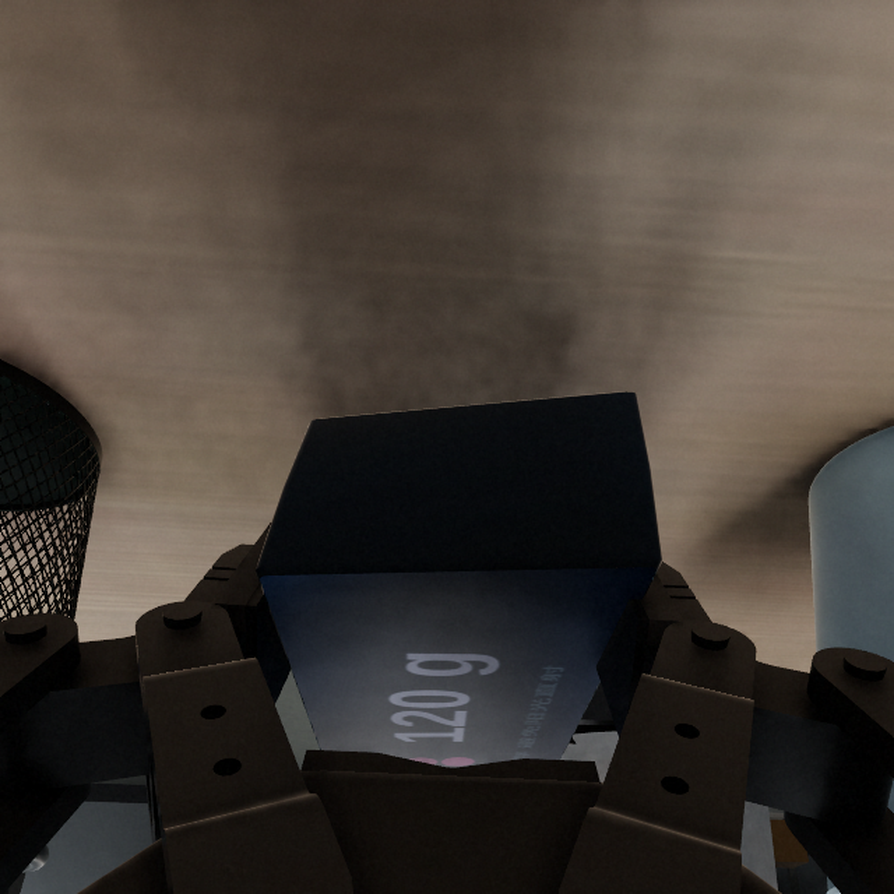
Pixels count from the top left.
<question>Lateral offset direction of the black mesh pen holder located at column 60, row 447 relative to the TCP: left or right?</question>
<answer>I'd say left.</answer>
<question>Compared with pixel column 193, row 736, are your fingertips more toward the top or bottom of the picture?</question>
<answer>The fingertips are closer to the top edge than pixel column 193, row 736.</answer>
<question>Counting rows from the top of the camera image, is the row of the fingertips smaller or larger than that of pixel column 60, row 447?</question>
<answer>The row number is larger for the fingertips.</answer>
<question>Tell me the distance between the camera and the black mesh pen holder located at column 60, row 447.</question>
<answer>219 mm from the camera.</answer>
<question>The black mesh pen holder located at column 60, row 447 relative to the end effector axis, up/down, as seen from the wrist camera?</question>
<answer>Looks like 6 mm up.</answer>
